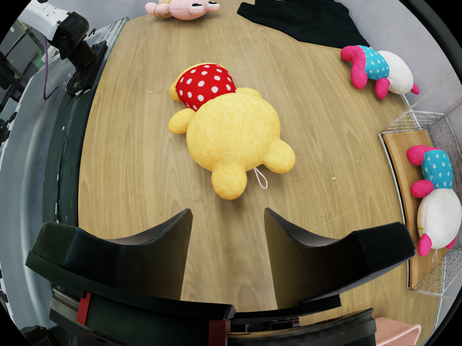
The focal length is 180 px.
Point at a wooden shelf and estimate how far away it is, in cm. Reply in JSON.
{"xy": [393, 138], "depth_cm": 22.5}
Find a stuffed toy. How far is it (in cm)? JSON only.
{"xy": [429, 159], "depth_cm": 17.0}
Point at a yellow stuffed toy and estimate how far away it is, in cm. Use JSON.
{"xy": [232, 147], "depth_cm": 16.8}
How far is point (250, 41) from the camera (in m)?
0.314
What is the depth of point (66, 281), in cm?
2.3
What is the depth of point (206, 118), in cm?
17.1
